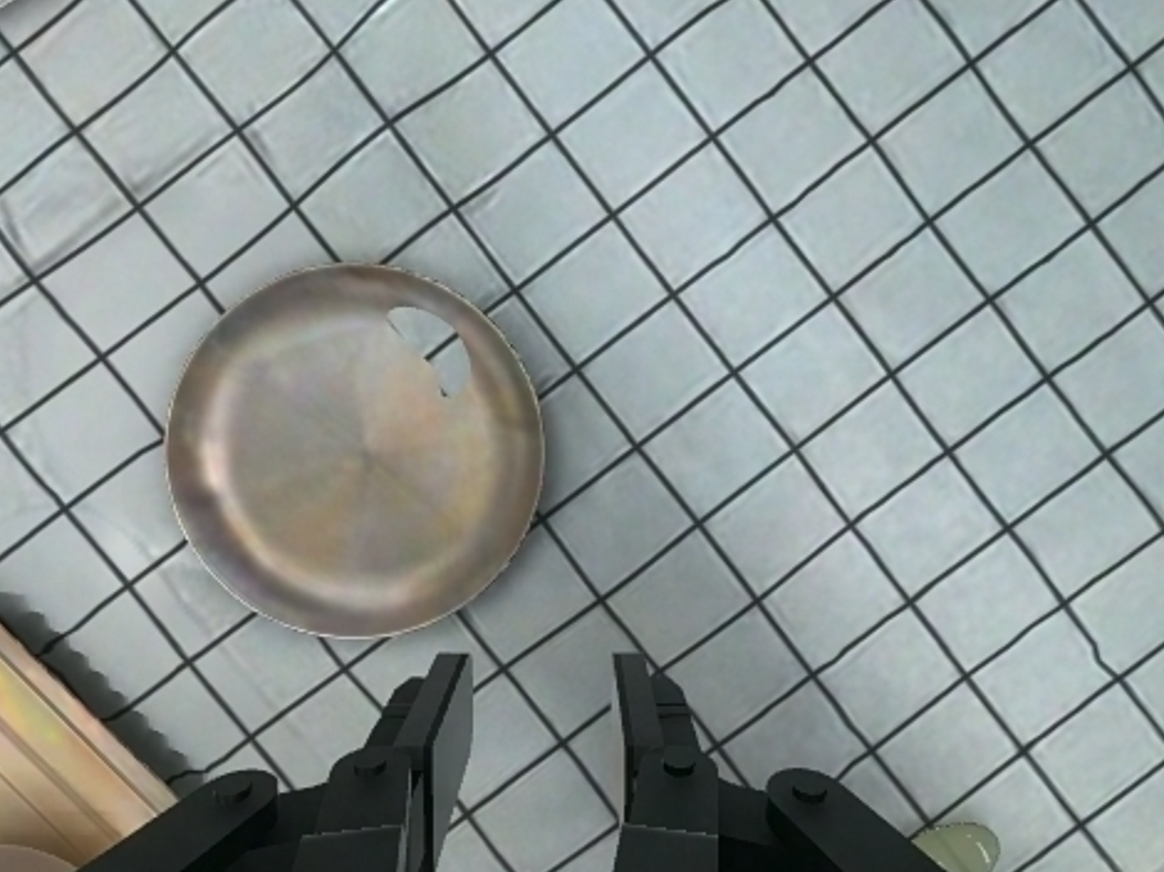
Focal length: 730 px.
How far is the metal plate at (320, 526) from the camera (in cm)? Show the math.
Physical size ≈ 13.9 cm
Opposite edges: (163, 450), (544, 450)
Size in pixels = 544 − 163 = 381 px
Distance = focal length × physical size ÷ size in pixels = 730 × 13.9 ÷ 381 = 26.6 cm
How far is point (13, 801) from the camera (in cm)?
27.8
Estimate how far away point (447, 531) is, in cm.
27.6
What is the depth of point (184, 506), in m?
0.266
